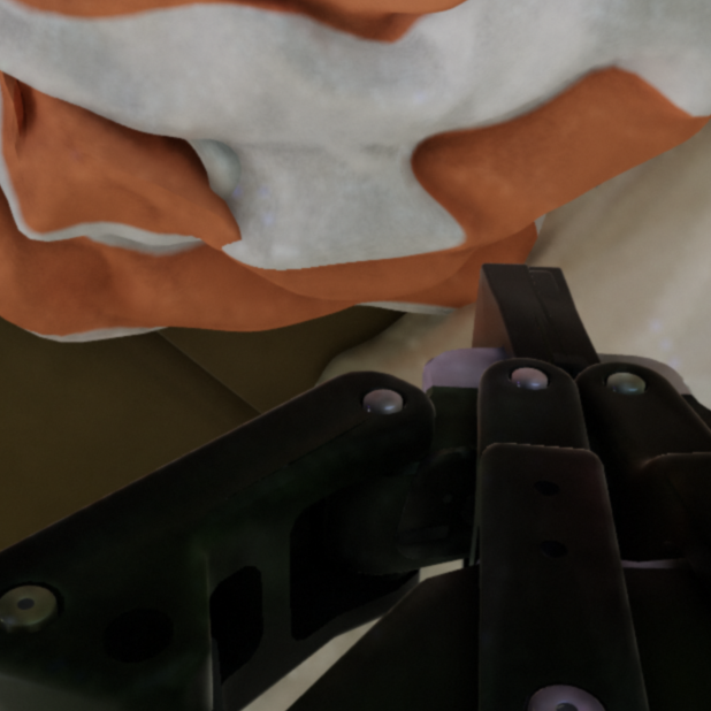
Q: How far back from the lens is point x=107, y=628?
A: about 8.5 cm
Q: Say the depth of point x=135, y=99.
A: about 37.7 cm
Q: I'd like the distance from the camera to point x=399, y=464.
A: about 11.5 cm
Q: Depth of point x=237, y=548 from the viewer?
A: about 10.1 cm
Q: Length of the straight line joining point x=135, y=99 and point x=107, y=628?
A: about 32.0 cm
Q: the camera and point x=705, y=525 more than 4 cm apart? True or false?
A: true
